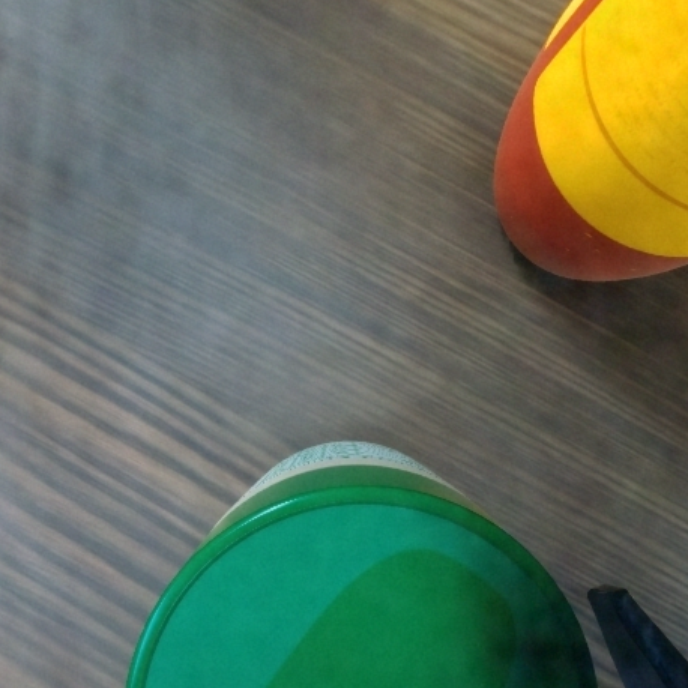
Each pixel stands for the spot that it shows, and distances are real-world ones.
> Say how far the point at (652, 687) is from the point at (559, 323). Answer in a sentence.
The direct distance between the point at (652, 687) and the point at (559, 323) works out to 94mm.
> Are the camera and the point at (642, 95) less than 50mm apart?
no
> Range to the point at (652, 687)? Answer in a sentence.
Looking through the camera, the point at (652, 687) is about 112mm away.
